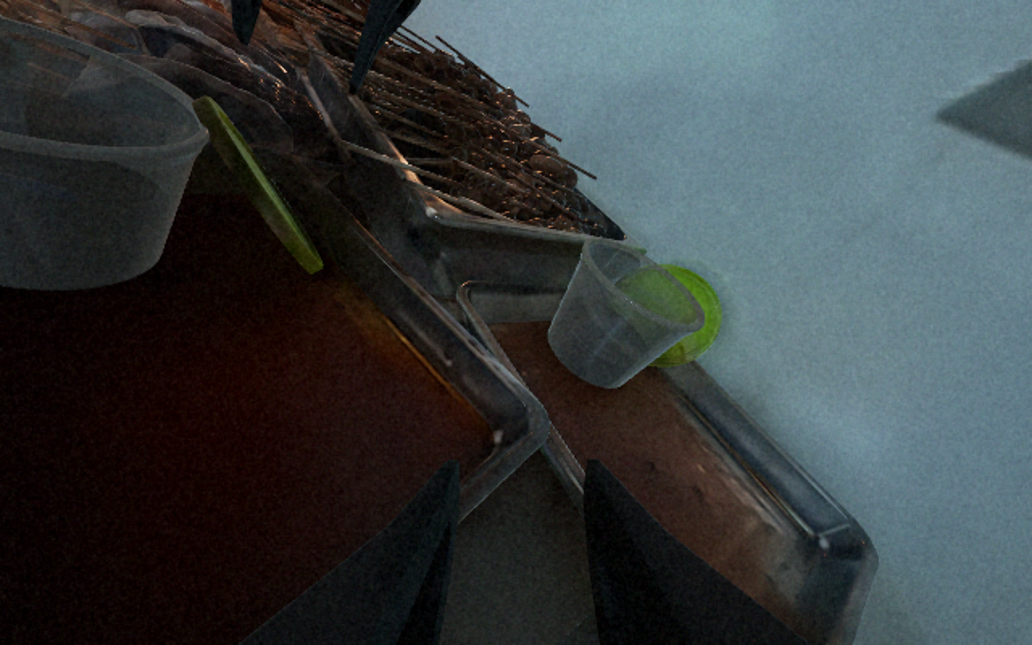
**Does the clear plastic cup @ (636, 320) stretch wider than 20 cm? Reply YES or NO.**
NO.

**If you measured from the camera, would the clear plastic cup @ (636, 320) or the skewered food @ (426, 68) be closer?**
clear plastic cup

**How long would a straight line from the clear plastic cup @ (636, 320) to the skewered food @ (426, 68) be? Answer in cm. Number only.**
41.4

